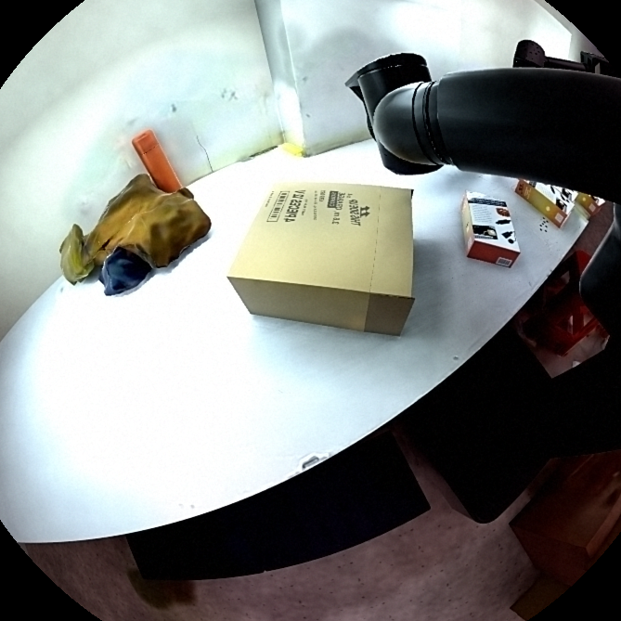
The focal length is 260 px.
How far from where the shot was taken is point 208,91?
0.499 metres

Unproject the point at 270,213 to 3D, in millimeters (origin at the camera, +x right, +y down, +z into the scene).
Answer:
(-63, -153, 390)

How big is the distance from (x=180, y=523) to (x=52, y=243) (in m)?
1.021

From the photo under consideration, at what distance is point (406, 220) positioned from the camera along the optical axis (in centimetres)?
34.5

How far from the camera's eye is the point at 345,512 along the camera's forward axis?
2.012 feet

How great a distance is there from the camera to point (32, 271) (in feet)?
1.740

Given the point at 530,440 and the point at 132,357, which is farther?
the point at 530,440

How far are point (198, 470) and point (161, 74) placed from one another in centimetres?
86.1

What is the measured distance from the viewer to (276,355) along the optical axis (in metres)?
0.392

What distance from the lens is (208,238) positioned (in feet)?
1.800

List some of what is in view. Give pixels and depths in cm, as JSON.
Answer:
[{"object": "brown cardboard carton", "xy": [328, 271], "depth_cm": 32.1}, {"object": "orange container", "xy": [165, 183], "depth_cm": 59.0}, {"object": "red stool", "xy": [566, 303], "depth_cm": 77.4}, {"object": "product box", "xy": [491, 215], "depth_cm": 41.4}, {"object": "dark blue cloth", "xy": [123, 262], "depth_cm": 47.1}, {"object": "crumpled brown cloth", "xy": [157, 240], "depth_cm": 47.7}]

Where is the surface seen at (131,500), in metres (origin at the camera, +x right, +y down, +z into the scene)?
(-0.303, 0.322, 0.288)

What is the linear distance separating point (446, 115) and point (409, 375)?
1.047ft

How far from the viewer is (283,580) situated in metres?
0.700

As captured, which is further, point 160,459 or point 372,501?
point 372,501

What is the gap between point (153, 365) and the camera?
40.9 cm

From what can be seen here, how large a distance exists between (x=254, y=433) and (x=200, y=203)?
0.587m

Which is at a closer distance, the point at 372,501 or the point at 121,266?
the point at 121,266
